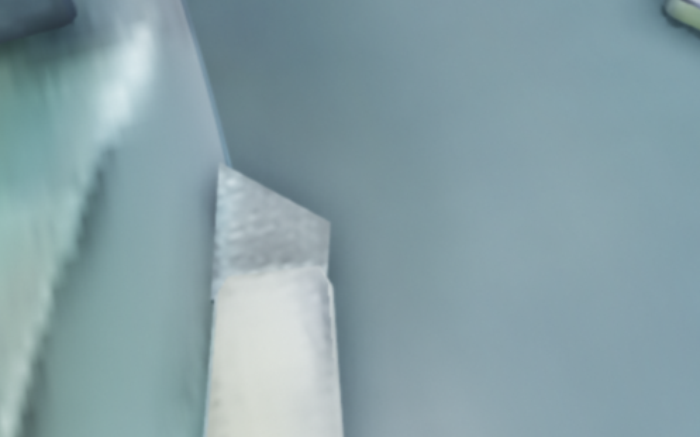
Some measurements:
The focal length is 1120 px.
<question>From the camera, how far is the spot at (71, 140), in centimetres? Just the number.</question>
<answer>21.5</answer>
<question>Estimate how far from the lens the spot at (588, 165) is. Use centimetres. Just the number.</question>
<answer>21.4</answer>
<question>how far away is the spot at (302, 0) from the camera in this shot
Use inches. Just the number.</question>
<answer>9.2</answer>
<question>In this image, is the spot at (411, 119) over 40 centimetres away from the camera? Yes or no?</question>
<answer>No</answer>
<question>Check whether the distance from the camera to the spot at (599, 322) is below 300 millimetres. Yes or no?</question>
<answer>Yes</answer>
